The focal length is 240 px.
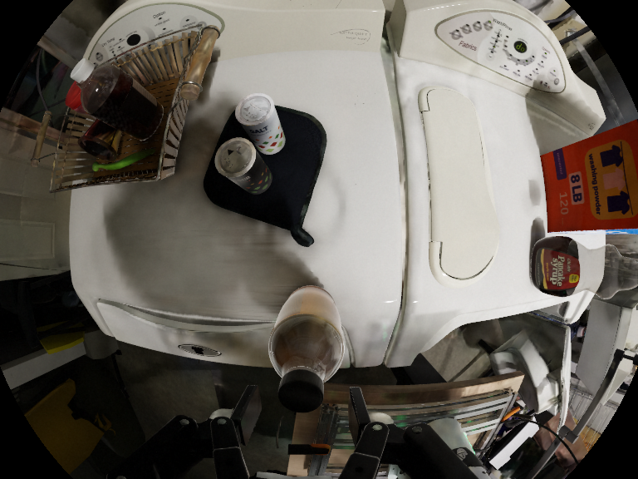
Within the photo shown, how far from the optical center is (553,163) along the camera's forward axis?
27.0 cm

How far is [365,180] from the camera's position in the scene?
12.21 inches

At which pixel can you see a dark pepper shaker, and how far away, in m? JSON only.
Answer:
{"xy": [256, 178], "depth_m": 0.238}

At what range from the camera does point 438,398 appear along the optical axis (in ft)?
1.28

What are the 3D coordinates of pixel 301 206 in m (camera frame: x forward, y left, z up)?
(0.302, 0.022, 0.042)

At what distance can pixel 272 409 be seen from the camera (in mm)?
1219

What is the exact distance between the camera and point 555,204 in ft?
0.92

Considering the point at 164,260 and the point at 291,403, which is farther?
the point at 164,260

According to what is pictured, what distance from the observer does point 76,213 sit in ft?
1.03

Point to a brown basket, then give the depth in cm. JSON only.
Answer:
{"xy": [203, 51], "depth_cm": 16.7}

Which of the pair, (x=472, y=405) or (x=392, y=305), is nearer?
(x=392, y=305)

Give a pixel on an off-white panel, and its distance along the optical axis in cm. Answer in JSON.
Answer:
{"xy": [461, 213], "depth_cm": 29.3}

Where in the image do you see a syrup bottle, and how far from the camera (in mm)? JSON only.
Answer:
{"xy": [575, 270], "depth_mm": 200}

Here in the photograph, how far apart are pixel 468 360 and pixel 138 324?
5.661 ft

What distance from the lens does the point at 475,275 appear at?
0.30 meters

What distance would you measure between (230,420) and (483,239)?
36.0cm

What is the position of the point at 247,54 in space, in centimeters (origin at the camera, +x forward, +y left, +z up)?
(30.6, 12.2, 31.7)

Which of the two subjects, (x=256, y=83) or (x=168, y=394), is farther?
(x=168, y=394)

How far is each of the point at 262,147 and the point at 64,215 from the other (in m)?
1.75

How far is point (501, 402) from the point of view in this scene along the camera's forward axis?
1.194ft

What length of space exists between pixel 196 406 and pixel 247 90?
6.035ft
